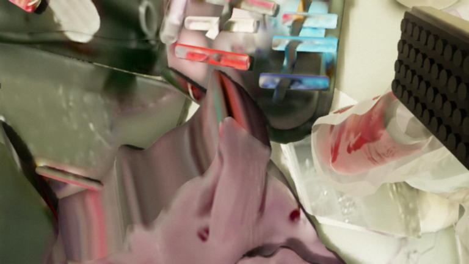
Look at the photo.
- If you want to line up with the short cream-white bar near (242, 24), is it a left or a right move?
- Should be right.
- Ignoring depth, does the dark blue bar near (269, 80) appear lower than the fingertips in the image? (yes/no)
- Yes.
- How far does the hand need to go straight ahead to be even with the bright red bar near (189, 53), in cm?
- Roughly 25.4 cm.
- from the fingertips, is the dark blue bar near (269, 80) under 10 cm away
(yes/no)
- no
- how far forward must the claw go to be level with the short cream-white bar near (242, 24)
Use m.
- The short cream-white bar near (242, 24) is 0.256 m ahead.
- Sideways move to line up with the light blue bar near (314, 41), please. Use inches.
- For the light blue bar near (314, 41): 3.1 in to the right.
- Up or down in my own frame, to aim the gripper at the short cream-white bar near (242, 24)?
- In the gripper's own frame, pointing straight at the short cream-white bar near (242, 24) requires the gripper to move down.
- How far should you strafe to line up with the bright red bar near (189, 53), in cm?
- It comes to 1.5 cm to the left.
